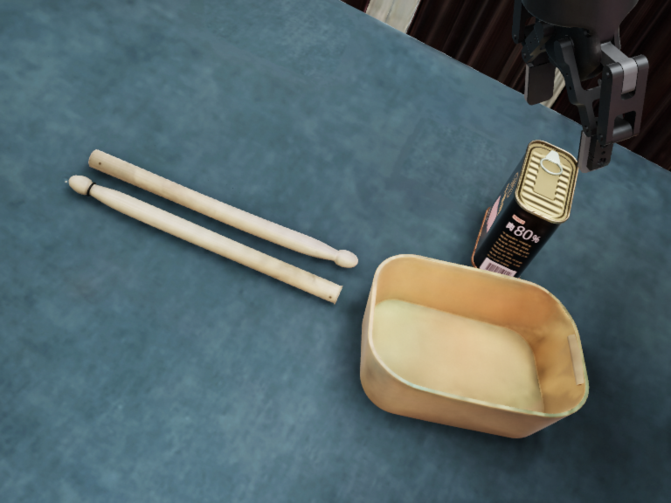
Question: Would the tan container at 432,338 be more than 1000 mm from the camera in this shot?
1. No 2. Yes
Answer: 1. No

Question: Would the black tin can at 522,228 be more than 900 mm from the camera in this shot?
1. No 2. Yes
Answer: 1. No

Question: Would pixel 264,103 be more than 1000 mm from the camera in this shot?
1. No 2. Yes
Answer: 1. No

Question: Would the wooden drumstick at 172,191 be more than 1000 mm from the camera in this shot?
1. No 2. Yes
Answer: 1. No

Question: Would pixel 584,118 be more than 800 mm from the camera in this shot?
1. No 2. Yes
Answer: 1. No

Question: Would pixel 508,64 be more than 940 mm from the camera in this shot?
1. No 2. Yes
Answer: 2. Yes

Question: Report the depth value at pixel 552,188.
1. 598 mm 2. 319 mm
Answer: 1. 598 mm

